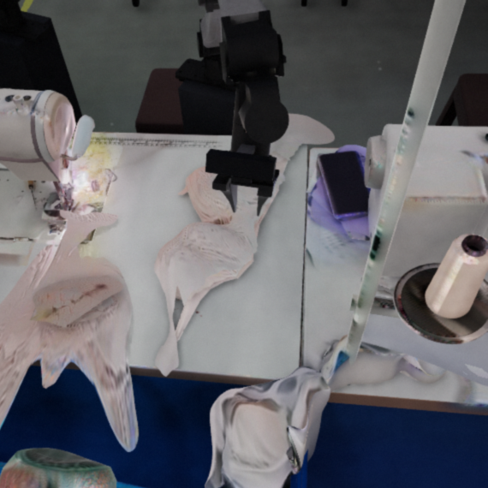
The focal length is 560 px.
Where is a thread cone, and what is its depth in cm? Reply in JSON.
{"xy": [469, 276], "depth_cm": 58.5}
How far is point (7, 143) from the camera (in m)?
0.893
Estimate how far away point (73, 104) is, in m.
1.698
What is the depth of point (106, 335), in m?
0.878
